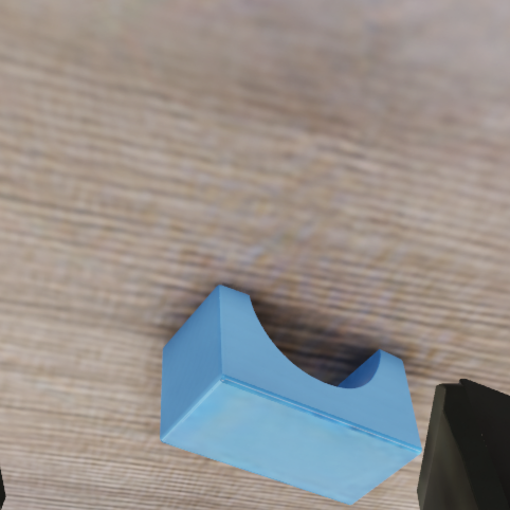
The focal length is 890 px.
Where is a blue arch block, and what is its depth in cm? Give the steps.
Position in the image: (366, 425)
Edges: (162, 354), (419, 439)
Size in the image = √((419 - 162)² + (439 - 354)²) = 271 px
Real size ≈ 6.8 cm
Depth = focal length × real size / size in the image = 890 × 6.8 / 271 = 22.3 cm
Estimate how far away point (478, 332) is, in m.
0.237
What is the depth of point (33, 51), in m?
0.179
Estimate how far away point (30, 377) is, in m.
0.250
